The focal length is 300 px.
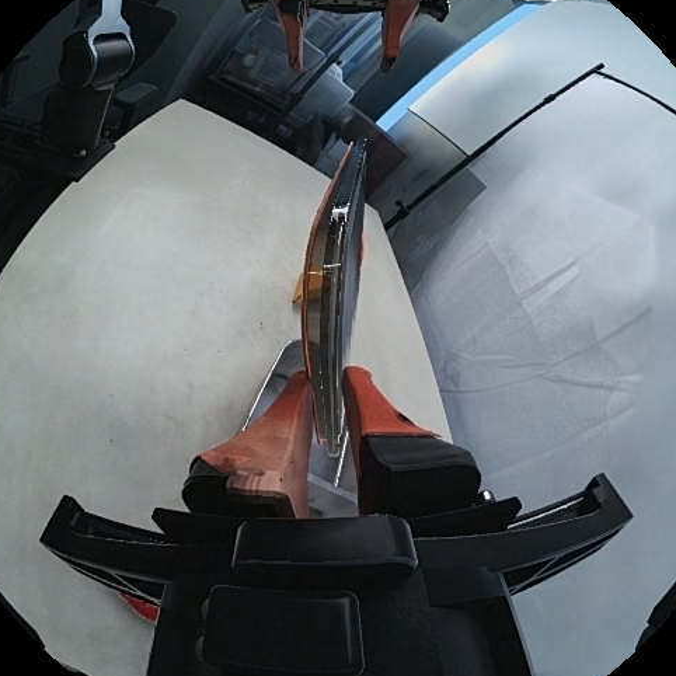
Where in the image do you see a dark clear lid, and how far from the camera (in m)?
(338, 239), 0.083 m

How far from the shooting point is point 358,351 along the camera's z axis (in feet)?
1.517

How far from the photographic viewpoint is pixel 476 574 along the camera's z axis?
0.099ft

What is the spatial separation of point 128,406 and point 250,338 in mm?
162

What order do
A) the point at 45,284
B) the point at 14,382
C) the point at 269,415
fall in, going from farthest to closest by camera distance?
the point at 45,284 > the point at 14,382 > the point at 269,415

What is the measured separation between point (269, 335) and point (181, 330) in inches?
4.41

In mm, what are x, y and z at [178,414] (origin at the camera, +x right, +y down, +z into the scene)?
(-144, 69, 236)

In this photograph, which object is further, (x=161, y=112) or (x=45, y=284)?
(x=161, y=112)

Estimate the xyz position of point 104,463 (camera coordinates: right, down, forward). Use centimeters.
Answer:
(-18.5, 9.9, 16.8)

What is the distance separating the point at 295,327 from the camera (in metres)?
0.396

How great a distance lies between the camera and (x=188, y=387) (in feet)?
0.838

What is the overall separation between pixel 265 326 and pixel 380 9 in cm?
36.9

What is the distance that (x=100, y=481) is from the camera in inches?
6.24

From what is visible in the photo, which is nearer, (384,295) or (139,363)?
(139,363)

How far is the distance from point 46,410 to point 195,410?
0.463ft

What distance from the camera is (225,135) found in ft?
1.806

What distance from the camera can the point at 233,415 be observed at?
27.3 cm

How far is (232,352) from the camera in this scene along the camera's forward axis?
1.015 feet
